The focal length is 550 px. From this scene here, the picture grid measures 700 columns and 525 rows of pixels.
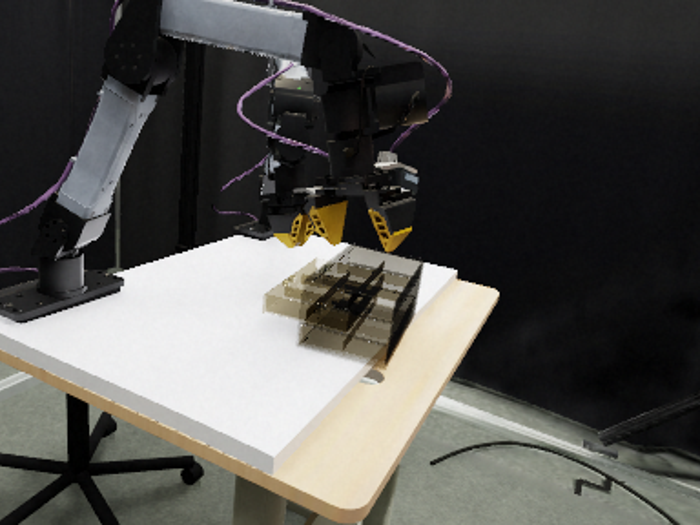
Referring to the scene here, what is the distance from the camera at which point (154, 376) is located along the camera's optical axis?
652mm

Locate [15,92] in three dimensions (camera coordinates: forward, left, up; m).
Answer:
(2.216, 1.401, 0.715)

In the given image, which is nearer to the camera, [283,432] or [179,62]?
[283,432]

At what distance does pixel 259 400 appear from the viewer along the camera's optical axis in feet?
2.100

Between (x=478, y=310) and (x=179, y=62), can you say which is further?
(x=478, y=310)

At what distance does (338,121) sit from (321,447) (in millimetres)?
380

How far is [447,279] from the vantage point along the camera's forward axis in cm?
118.4

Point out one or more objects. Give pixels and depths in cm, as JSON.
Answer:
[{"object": "translucent brown drawer box", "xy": [360, 310], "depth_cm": 74.6}]

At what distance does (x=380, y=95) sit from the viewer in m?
0.656

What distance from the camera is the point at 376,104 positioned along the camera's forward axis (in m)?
0.666

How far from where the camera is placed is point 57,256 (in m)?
0.752

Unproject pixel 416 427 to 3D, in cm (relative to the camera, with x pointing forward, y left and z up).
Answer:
(68.0, -8.0, -20.1)

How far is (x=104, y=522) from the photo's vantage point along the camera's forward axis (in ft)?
3.995

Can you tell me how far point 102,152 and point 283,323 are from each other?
362mm

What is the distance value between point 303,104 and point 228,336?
1.343ft

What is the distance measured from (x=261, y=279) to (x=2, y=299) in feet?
1.420

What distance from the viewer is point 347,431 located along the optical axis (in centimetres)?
64.5

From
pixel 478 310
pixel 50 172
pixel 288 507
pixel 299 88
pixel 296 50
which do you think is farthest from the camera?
pixel 50 172
